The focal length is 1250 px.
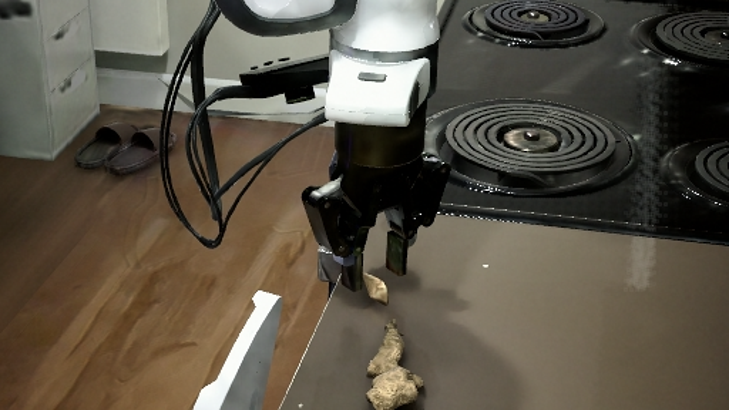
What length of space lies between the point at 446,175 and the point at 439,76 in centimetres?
52.7

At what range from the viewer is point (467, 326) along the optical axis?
1.072 metres

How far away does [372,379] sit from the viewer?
100.3 centimetres

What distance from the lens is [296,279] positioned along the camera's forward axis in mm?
2901

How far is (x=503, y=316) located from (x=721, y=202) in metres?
0.324

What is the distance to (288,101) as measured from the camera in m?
1.053

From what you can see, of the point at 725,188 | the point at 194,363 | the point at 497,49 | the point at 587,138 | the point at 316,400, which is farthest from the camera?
the point at 194,363

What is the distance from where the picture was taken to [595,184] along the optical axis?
1.313 m

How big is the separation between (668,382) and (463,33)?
2.708 ft

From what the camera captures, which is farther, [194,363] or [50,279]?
[50,279]

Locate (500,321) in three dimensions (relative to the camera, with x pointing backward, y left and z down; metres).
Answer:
(-1.081, -0.117, 0.100)

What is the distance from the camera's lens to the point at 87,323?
2.727 meters

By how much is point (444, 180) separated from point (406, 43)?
0.166m

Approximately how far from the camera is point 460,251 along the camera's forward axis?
1.187 m

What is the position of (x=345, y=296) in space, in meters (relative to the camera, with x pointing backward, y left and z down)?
(-1.113, 0.017, 0.082)

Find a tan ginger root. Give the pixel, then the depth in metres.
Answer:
[397,390], 0.956 metres

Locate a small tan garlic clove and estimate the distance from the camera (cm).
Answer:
[379,285], 109.0 cm

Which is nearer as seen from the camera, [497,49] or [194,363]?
[497,49]

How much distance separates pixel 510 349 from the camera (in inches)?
41.04
